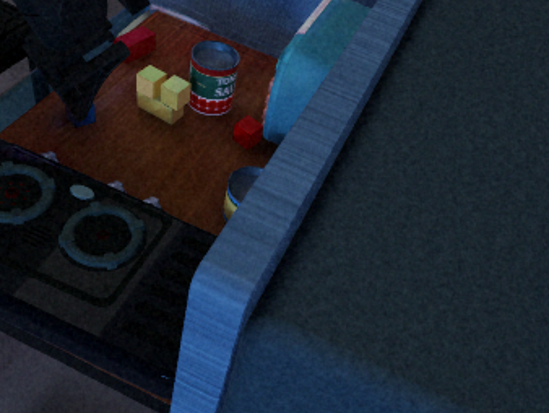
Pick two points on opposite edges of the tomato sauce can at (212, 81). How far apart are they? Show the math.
Real span ≈ 10.5 cm
Opposite edges: (208, 115), (217, 40)
Span in pixels = sqrt((217 - 208)^2 + (115 - 40)^2) = 76 px
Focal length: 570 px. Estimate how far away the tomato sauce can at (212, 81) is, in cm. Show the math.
Distance = focal length * real span / span in pixels = 570 * 10.5 / 76 = 78.8 cm
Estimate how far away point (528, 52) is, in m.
0.49
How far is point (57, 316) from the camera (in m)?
0.53
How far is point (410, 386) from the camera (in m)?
0.26
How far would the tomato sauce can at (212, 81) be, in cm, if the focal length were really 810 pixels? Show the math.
Distance = focal length * real span / span in pixels = 810 * 10.5 / 76 = 111.9 cm
